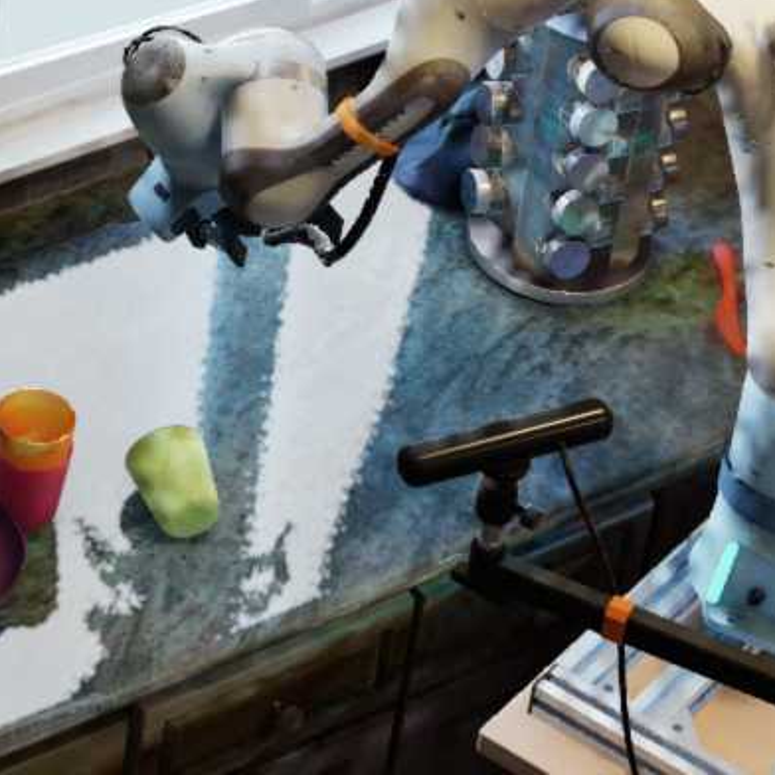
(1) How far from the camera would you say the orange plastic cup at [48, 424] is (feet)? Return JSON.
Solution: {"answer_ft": 12.3}
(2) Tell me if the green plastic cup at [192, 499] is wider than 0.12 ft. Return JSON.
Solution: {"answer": true}
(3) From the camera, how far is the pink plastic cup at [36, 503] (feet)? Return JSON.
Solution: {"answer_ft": 12.2}
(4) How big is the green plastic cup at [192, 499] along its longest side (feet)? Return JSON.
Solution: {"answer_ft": 0.3}
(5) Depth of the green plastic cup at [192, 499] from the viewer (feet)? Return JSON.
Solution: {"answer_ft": 12.2}
